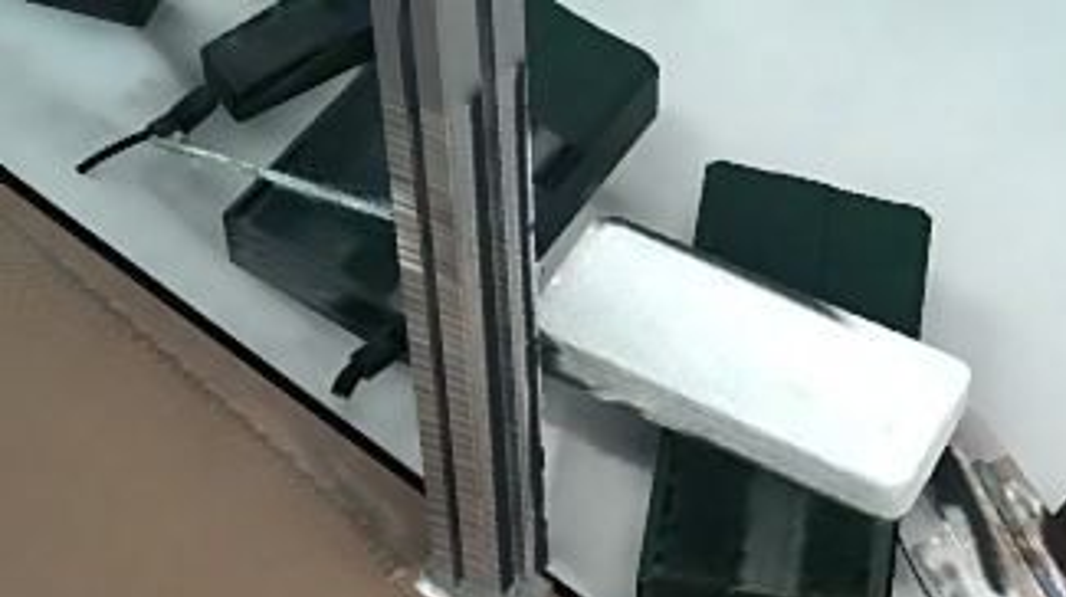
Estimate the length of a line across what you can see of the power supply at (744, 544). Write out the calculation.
Real span ≈ 12.6 cm
Edge pixels: (646, 527), (895, 572)
Span in pixels = √((895 − 646)² + (572 − 527)²) = 253 px
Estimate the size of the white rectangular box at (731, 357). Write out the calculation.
Real span ≈ 22.3 cm
Edge pixels: (551, 279), (940, 449)
Span in pixels = √((940 − 551)² + (449 − 279)²) = 425 px
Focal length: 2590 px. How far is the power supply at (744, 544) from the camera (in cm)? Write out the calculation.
Distance from the camera = focal length × real span ÷ span in pixels = 2590 × 12.6 ÷ 253 = 129.0 cm
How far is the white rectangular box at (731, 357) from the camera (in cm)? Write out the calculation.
Distance from the camera = focal length × real span ÷ span in pixels = 2590 × 22.3 ÷ 425 = 135.9 cm
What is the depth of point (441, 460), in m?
1.215
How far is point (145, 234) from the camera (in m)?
1.445
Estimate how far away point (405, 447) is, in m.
1.377
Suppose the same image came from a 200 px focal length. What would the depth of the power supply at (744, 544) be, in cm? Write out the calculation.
Distance from the camera = focal length × real span ÷ span in pixels = 200 × 12.6 ÷ 253 = 10.0 cm
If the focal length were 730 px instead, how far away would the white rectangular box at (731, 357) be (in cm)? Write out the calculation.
Distance from the camera = focal length × real span ÷ span in pixels = 730 × 22.3 ÷ 425 = 38.3 cm
